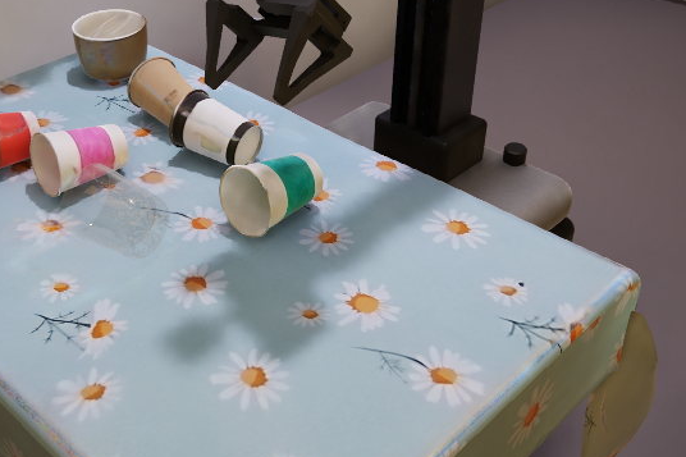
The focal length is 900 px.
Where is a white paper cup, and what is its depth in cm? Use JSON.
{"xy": [205, 115], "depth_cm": 103.4}
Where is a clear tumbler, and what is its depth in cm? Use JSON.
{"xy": [106, 209], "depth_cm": 88.7}
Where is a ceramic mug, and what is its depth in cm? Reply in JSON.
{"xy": [122, 44], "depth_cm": 120.9}
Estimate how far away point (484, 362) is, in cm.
77.5
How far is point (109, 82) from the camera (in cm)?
124.8
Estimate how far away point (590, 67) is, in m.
2.33
